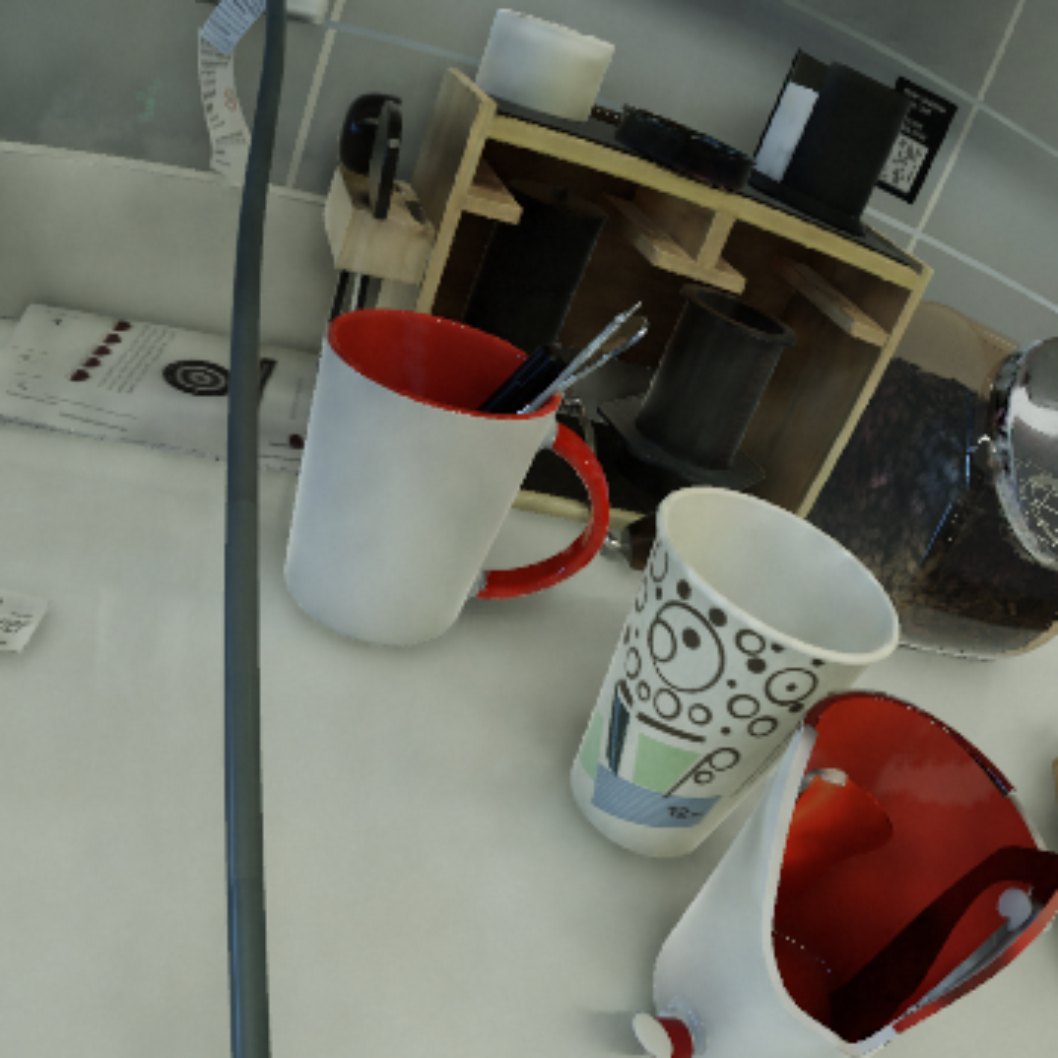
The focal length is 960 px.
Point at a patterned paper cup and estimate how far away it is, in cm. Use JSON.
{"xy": [743, 693], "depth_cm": 27.9}
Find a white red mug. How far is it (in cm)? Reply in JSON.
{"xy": [424, 515], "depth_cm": 34.2}
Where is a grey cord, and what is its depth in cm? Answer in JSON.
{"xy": [246, 772], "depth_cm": 20.3}
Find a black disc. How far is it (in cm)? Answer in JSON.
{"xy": [669, 137], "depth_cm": 38.6}
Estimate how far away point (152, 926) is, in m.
0.261
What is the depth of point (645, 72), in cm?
48.1
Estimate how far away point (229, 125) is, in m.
0.421
